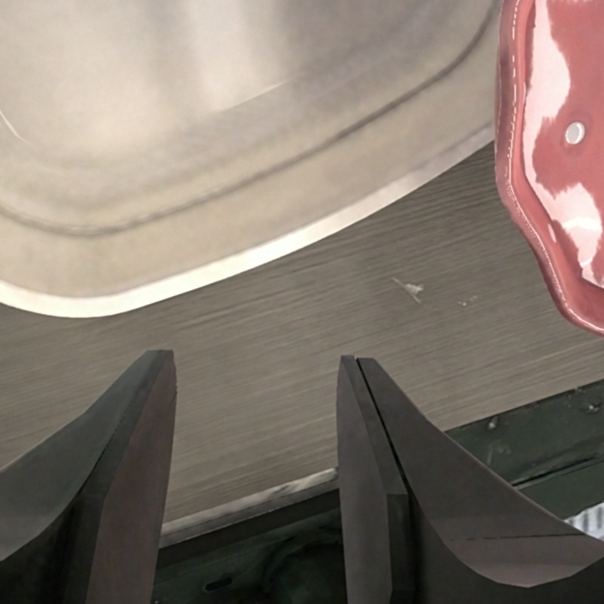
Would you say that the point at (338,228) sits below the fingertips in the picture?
No.
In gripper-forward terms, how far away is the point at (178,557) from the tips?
That'd be 6.1 centimeters.
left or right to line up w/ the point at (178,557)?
Left for the point at (178,557).
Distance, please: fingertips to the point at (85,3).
That's about 23.1 centimeters.
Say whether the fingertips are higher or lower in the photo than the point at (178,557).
In the photo, the fingertips appear higher than the point at (178,557).
